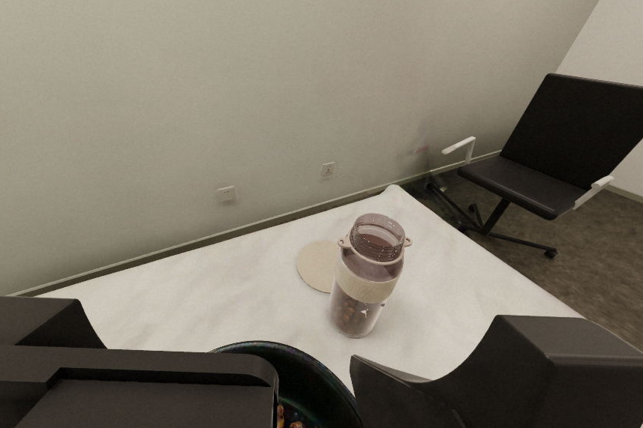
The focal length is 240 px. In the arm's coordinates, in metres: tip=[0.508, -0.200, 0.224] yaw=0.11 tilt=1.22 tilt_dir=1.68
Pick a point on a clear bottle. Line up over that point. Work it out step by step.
Clear bottle: at (365, 276)
Going straight down, the gripper lands at: (281, 426)
Gap right in the picture ≈ 0.092 m
Gap up in the picture ≈ 0.122 m
Picture right, in the arm's axes = (cos(yaw), sin(yaw)) = (cos(0.11), sin(0.11)) = (0.994, 0.110)
Picture up, in the arm's axes = (-sin(yaw), cos(yaw)) = (-0.110, 0.994)
Move = gap right × picture right + gap up × picture up = 0.092 × (0.994, 0.110) + 0.122 × (-0.110, 0.994) = (0.078, 0.131) m
Goal = tip + move = (0.508, -0.200) + (0.078, 0.131) = (0.586, -0.069) m
Length of the move = √(0.078² + 0.131²) = 0.152 m
Already lined up (within 0.02 m)? 0.152 ≥ 0.02, so no
